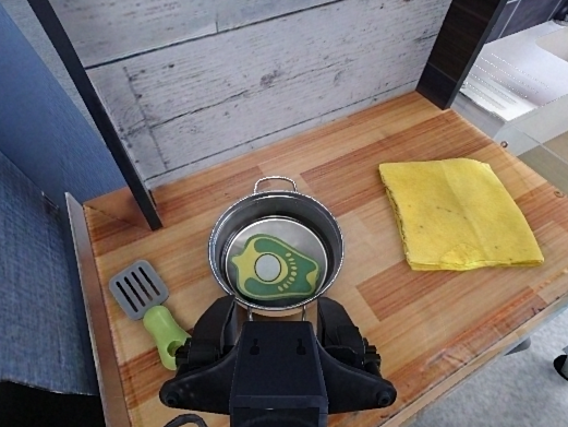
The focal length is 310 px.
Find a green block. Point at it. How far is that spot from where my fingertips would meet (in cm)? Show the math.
Where the fingertips would meet: at (276, 315), depth: about 19.6 cm
Green block: at (268, 268), depth: about 22.5 cm
Ahead = object depth - fingertip depth = 22.5 - 19.6 = 2.9 cm
Right of the fingertips: about -0.5 cm
Down from the fingertips: about -2.5 cm
Total distance = sqrt(ahead^2 + right^2 + down^2) = sqrt(2.9^2 + (-0.5)^2 + (-2.5)^2) = 3.9 cm
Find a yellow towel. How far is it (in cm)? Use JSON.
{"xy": [445, 229], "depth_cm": 26.2}
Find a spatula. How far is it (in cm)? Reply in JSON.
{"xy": [159, 313], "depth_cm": 21.5}
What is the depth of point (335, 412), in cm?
13.5
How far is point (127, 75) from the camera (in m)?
0.211
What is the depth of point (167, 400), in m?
0.130
